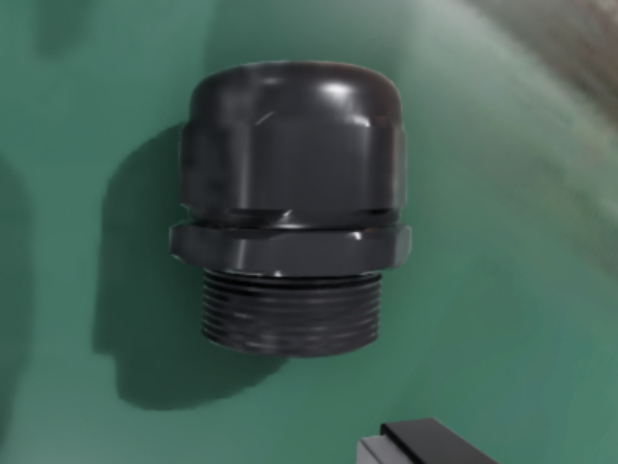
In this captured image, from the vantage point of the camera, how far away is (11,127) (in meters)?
0.118

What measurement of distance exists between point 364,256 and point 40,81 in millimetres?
76

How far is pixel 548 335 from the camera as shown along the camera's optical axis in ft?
0.495

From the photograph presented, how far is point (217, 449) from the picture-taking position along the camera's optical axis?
0.135 m

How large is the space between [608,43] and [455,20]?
0.047 m

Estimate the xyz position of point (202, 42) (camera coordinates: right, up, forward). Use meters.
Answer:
(-0.022, 0.040, 0.125)

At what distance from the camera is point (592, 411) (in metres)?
0.157

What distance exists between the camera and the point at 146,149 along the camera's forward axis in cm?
12.5

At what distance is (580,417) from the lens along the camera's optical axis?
15.6 centimetres

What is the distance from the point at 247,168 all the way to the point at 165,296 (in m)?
0.048

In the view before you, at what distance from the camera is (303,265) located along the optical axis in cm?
9.4

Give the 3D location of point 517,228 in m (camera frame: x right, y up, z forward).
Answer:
(0.050, 0.000, 0.146)

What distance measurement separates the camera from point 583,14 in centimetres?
14.6

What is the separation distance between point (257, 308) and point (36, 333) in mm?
56

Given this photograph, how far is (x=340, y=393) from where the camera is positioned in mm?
140

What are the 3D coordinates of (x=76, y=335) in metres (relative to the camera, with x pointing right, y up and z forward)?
(-0.048, -0.023, 0.126)
